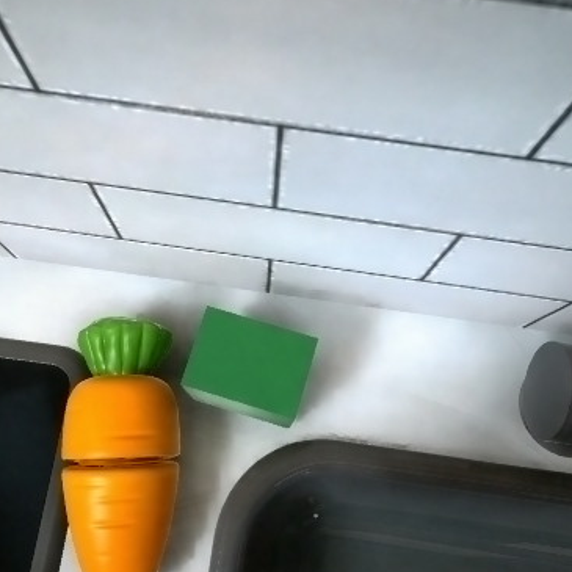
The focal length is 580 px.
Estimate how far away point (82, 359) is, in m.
0.213
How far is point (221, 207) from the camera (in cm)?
15.5
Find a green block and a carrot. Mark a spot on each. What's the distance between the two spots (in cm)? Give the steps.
Green block: at (234, 375), depth: about 17.5 cm
Carrot: at (129, 505), depth: about 16.9 cm
Gap in the image plane: about 4.9 cm
Depth gap = 17.5 - 16.9 = 0.6 cm
Straight-line distance = sqrt(gap in the image plane^2 + depth gap^2) = sqrt(4.9^2 + 0.6^2) = 4.9 cm
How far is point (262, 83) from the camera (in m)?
0.103
